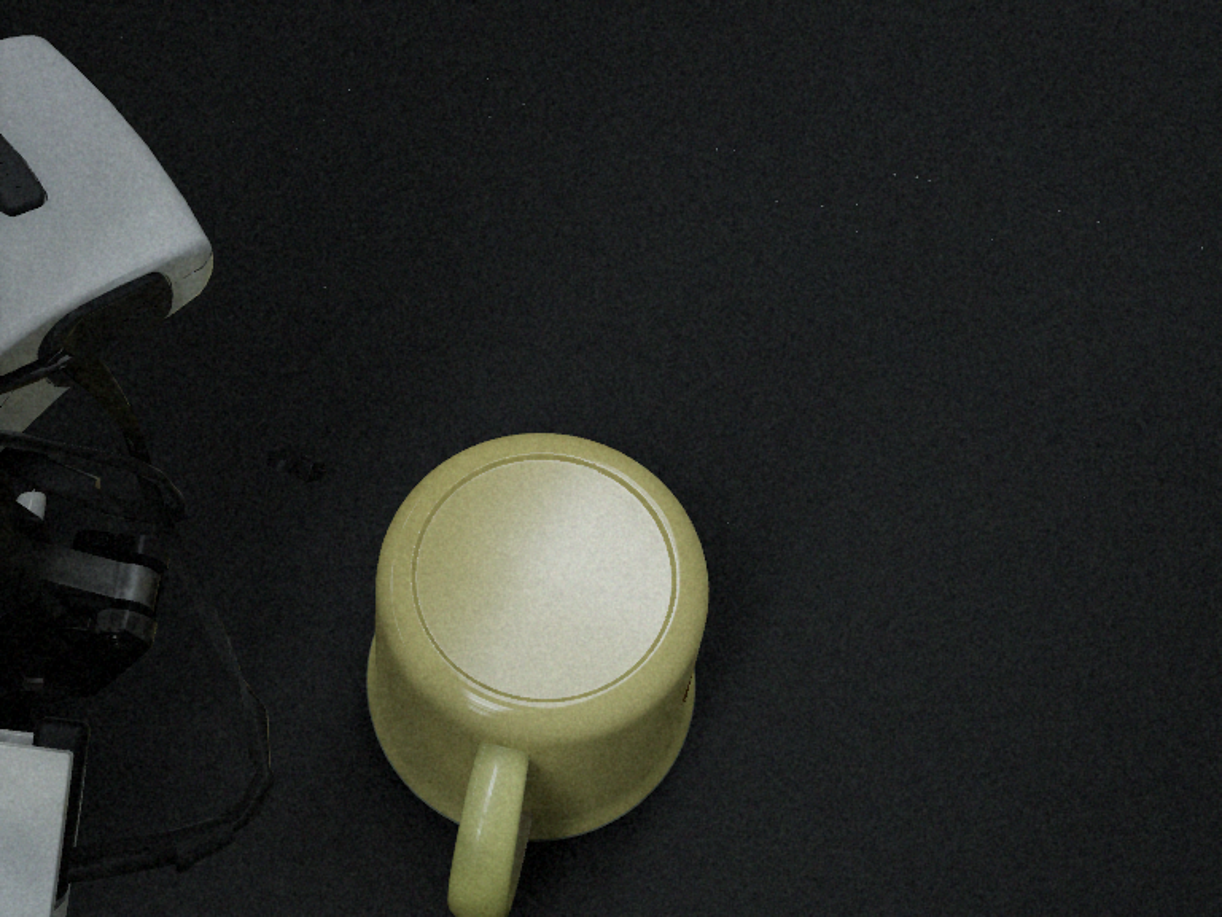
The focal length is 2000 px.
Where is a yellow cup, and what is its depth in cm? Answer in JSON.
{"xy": [537, 736], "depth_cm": 49.4}
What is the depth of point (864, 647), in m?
0.600
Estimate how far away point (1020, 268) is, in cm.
65.8
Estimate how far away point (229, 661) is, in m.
0.401
